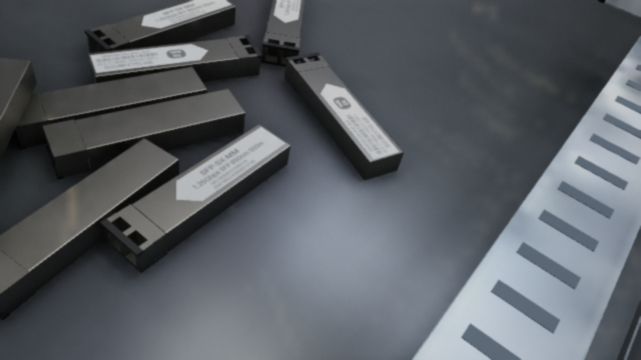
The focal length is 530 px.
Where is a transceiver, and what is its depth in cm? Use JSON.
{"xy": [374, 157], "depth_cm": 16.5}
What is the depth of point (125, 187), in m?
0.140
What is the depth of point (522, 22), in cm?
26.7
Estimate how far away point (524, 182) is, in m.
0.182
